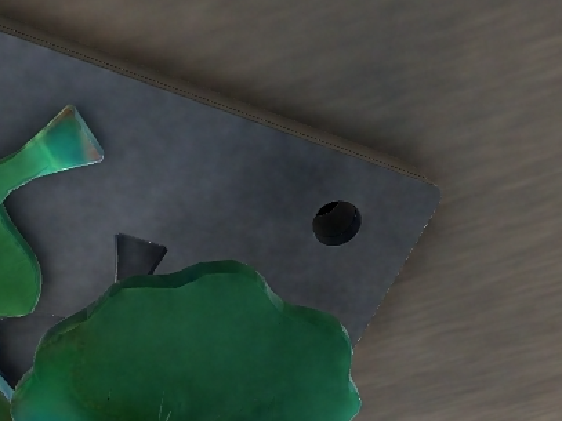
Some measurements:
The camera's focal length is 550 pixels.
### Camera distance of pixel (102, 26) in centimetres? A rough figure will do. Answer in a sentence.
Its depth is about 12 centimetres.

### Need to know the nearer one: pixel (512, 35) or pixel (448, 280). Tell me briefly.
Should be pixel (512, 35).

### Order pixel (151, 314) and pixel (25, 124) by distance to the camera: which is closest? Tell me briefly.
Pixel (151, 314).

